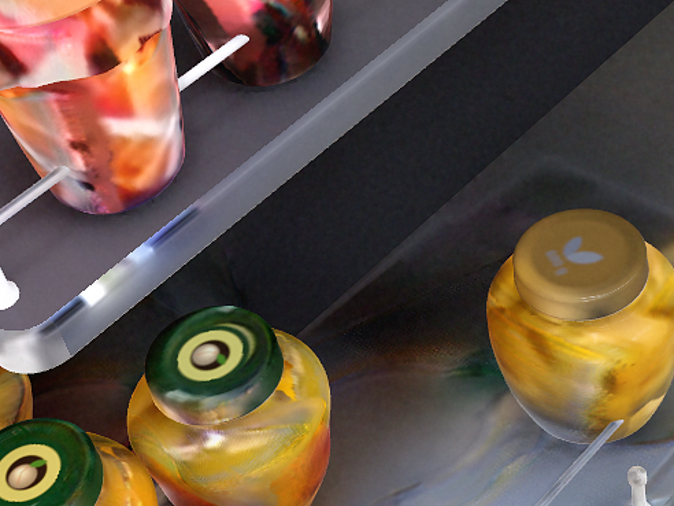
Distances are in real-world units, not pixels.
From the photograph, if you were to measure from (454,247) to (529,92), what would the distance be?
0.15m

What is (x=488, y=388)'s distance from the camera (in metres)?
1.06

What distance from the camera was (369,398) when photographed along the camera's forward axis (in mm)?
1078

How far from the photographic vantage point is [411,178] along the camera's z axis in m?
1.16

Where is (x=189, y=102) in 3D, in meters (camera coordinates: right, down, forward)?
(-0.072, -0.073, 0.749)

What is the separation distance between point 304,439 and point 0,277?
32.2cm

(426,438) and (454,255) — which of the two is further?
(454,255)

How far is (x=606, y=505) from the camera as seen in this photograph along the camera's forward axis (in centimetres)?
97.7

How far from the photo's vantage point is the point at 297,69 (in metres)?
0.74

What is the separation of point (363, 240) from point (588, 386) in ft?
0.86

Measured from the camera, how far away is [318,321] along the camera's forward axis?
1141 mm

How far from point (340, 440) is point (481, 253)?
199 millimetres

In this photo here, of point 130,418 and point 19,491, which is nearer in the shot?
point 19,491

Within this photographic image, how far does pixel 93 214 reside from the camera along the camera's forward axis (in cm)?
70.0

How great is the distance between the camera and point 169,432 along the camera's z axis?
944 millimetres

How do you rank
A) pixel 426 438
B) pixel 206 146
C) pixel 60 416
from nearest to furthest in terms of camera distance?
pixel 206 146, pixel 426 438, pixel 60 416

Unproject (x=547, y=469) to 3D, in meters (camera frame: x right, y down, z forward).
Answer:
(0.139, 0.143, 1.006)
